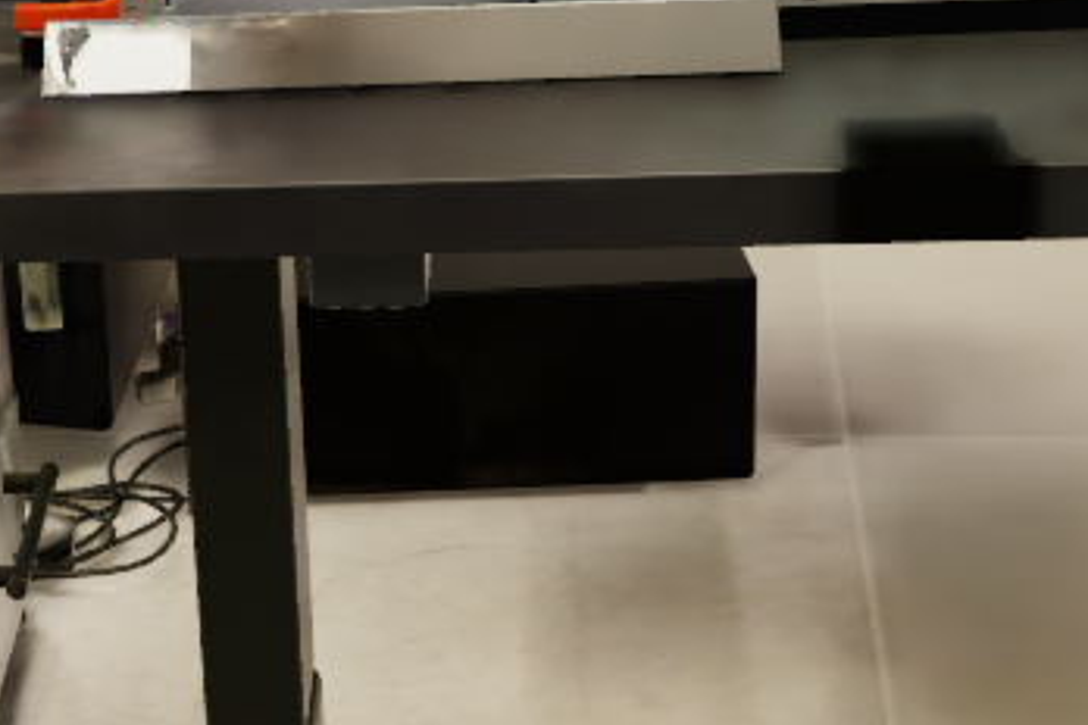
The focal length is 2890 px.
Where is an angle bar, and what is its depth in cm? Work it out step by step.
Pixel: (664, 29)
Opposite edges: (44, 61), (778, 33)
Size in the image = sqrt((778 - 44)^2 + (61 - 33)^2) = 735 px
Real size ≈ 25.9 cm
Distance from the camera = focal length * real size / size in the image = 2890 * 25.9 / 735 = 101.8 cm
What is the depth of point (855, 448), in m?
2.486
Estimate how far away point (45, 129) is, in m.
1.006
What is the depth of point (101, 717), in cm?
211.5
